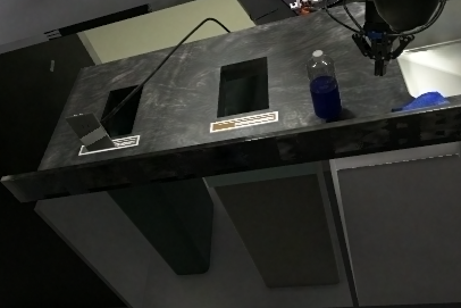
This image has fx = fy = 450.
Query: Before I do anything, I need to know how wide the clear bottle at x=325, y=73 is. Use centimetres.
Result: 6.4 cm.
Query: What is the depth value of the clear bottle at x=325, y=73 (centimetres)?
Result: 100.6 cm.
